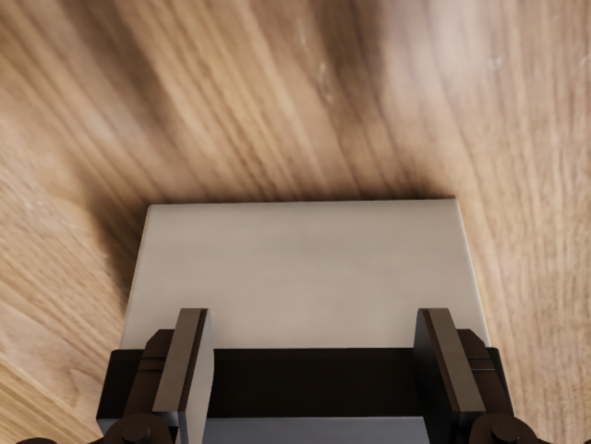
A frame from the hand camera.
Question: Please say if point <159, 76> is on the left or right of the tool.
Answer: left

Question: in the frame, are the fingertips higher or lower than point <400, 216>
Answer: lower

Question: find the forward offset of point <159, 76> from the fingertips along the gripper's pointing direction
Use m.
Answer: 0.062 m

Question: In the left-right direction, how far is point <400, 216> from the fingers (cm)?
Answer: right: 3.1 cm

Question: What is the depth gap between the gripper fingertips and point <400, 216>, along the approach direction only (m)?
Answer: 0.069 m

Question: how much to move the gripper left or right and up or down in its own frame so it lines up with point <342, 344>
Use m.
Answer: right: 0.009 m, then down: 0.018 m

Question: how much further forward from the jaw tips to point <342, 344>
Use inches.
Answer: 0.9 in

